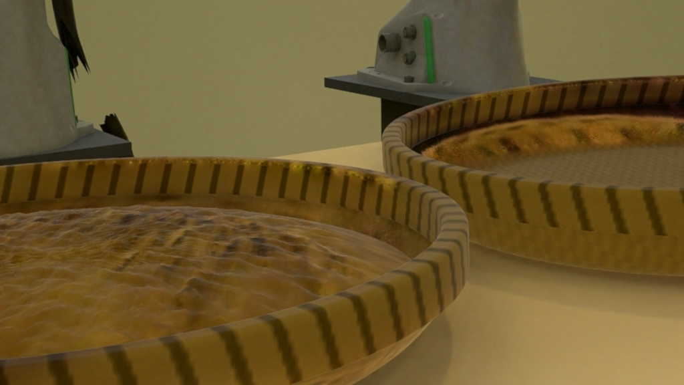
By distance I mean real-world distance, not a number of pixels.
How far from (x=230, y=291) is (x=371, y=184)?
0.186 m

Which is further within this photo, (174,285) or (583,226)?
(583,226)

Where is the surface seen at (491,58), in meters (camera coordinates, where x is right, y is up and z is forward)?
(0.167, 0.150, 1.199)

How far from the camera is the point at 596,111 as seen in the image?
3.096ft

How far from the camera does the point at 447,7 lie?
119.5 cm

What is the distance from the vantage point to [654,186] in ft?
2.571

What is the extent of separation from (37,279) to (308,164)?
226 millimetres

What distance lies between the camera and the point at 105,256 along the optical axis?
0.528 metres

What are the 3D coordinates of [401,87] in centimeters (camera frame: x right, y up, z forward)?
(6.8, 12.0, 122.3)

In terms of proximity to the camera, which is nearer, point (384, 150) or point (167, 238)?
point (167, 238)

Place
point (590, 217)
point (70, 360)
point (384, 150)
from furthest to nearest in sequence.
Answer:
point (384, 150), point (590, 217), point (70, 360)

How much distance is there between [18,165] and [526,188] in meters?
0.344

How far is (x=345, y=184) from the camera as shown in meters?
0.657

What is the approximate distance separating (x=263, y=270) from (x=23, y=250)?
5.26 inches

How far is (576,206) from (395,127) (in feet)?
0.739

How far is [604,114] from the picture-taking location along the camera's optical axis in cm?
94.3

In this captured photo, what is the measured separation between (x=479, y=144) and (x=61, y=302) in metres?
0.502

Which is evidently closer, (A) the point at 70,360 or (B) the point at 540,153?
(A) the point at 70,360

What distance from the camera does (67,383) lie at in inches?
13.21

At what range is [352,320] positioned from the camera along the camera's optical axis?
0.390 m

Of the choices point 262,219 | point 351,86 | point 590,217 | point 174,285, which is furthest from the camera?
point 351,86

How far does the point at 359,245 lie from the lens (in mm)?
574

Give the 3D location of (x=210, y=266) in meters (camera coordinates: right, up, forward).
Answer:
(-0.063, -0.035, 0.510)
